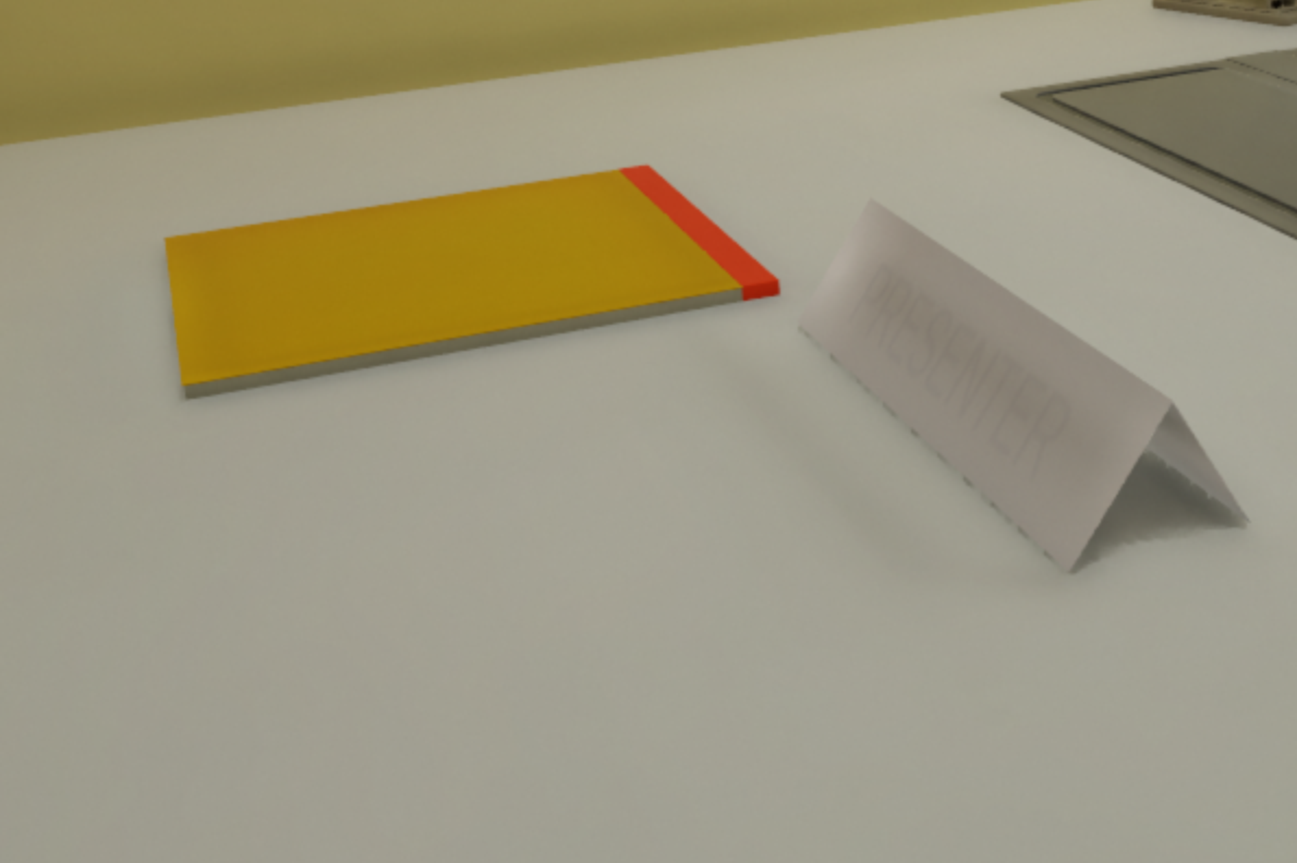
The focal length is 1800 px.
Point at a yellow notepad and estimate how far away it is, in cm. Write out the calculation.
Position in the image: (506, 260)
Endpoints: (174, 319), (718, 228)
Apparent size = sqrt((718 - 174)^2 + (319 - 228)^2) = 552 px
Physical size ≈ 21.0 cm
Distance = focal length * physical size / apparent size = 1800 * 21.0 / 552 = 68.5 cm
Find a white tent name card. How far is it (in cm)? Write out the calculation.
Position in the image: (879, 301)
Endpoints: (959, 470), (1080, 338)
Apparent size = sqrt((1080 - 959)^2 + (470 - 338)^2) = 179 px
Physical size ≈ 5.4 cm
Distance = focal length * physical size / apparent size = 1800 * 5.4 / 179 = 54.3 cm
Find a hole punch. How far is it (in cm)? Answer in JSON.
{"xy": [1278, 7], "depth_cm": 106.7}
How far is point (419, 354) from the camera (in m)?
0.631
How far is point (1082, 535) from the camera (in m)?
0.464
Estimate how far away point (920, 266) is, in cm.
58.9
